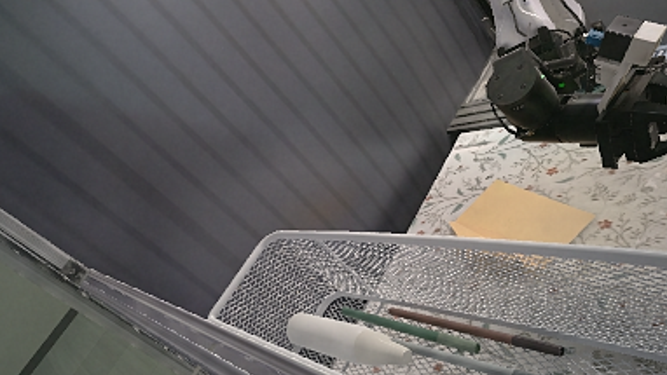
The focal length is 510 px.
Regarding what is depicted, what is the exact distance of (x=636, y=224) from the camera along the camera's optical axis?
75.1 centimetres

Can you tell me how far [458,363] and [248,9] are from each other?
730 millimetres

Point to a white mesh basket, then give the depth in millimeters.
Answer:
(611,255), 220 millimeters

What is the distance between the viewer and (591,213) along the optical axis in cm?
80.7

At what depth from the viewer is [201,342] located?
35.9 centimetres

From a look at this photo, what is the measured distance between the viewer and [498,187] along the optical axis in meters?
0.974

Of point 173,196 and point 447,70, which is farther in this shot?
point 447,70

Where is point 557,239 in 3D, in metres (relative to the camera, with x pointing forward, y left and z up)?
(0.809, -0.341, -0.083)

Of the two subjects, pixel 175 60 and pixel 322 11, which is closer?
pixel 175 60

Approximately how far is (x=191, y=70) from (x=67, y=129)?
0.217 meters

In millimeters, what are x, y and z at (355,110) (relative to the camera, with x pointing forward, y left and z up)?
(1033, -41, 150)

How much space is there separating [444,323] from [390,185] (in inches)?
29.05

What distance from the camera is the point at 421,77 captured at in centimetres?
115.9

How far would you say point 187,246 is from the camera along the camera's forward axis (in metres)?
0.809

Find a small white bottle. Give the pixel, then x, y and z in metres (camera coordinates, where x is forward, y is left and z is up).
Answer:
[348,344], at (0.379, -0.011, -0.120)

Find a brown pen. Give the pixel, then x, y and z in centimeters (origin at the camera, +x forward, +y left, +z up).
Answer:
(508, 337), at (32.6, -11.0, -9.6)

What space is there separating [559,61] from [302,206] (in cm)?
48.3

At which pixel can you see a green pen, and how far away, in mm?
[439,339], 357 mm

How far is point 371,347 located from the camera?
366 mm

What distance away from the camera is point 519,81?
594 mm

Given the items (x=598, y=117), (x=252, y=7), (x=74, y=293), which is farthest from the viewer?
(x=252, y=7)
